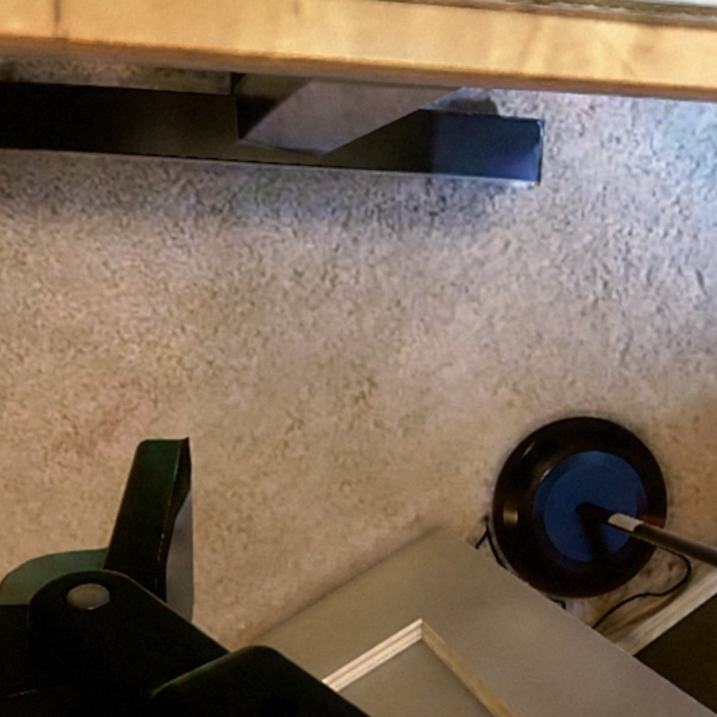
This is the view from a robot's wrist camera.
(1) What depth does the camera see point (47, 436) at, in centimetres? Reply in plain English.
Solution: Looking through the camera, point (47, 436) is about 128.4 centimetres away.
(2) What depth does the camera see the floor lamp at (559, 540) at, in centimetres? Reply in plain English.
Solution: Looking through the camera, the floor lamp at (559, 540) is about 139.4 centimetres away.
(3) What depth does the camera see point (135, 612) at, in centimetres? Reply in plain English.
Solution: Looking through the camera, point (135, 612) is about 11.0 centimetres away.
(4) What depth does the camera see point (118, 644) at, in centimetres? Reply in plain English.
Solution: Looking through the camera, point (118, 644) is about 10.5 centimetres away.
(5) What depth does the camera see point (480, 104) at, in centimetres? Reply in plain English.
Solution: Looking through the camera, point (480, 104) is about 137.3 centimetres away.
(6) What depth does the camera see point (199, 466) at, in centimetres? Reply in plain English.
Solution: Looking through the camera, point (199, 466) is about 132.6 centimetres away.
